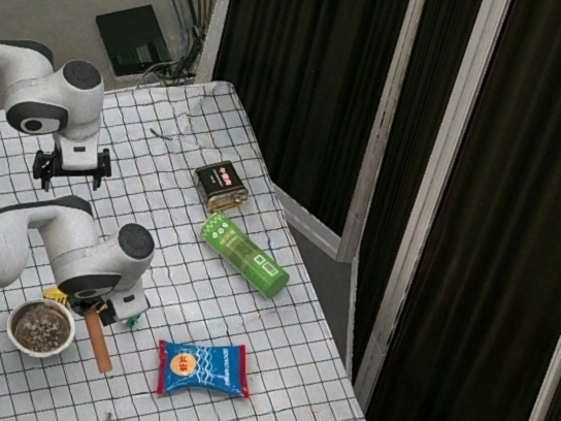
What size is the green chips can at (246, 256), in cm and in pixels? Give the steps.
Real size: about 19.0 cm
Opposite edges: (206, 219), (271, 280)
Size in pixels = sqrt((271 - 206)^2 + (280 - 219)^2) = 89 px
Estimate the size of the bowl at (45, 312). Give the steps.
Real size: about 13.5 cm
Opposite edges: (6, 327), (75, 327)
Size in pixels = 75 - 6 = 69 px
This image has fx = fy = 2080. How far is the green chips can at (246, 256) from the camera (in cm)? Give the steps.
Depth = focal length * real size / size in pixels = 2080 * 19.0 / 89 = 444.0 cm
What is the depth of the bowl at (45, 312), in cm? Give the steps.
Depth = focal length * real size / size in pixels = 2080 * 13.5 / 69 = 407.0 cm
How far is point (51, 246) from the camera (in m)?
3.62
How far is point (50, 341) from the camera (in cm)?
410.6
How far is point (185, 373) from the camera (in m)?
4.06
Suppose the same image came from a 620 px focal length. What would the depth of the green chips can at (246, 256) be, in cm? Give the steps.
Depth = focal length * real size / size in pixels = 620 * 19.0 / 89 = 132.4 cm
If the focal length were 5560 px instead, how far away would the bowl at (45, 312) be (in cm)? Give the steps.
Depth = focal length * real size / size in pixels = 5560 * 13.5 / 69 = 1087.8 cm
